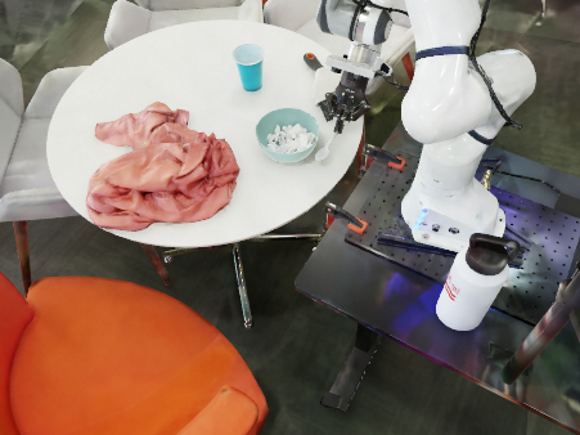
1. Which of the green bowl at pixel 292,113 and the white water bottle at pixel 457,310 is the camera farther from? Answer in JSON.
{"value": "green bowl"}
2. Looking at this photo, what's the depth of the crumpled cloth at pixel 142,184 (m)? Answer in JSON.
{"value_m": 1.34}
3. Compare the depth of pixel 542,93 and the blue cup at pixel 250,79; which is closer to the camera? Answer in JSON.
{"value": "blue cup at pixel 250,79"}
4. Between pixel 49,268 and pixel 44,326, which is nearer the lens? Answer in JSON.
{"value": "pixel 44,326"}
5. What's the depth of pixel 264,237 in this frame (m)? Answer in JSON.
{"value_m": 2.14}
